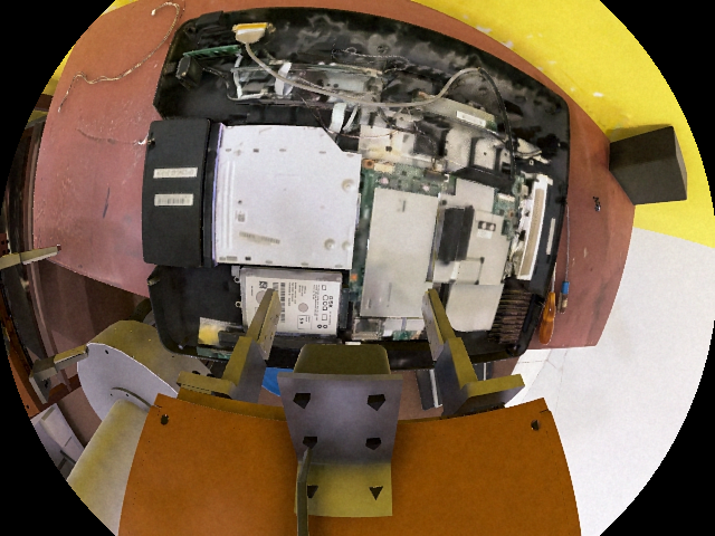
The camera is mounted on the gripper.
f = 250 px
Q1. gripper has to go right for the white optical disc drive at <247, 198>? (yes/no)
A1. no

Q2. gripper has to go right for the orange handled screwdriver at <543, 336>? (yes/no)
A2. yes

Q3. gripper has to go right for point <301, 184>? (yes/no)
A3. no

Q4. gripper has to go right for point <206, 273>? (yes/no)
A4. no

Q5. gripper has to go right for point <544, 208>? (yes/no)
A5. yes

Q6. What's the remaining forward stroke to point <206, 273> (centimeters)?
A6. 7.3

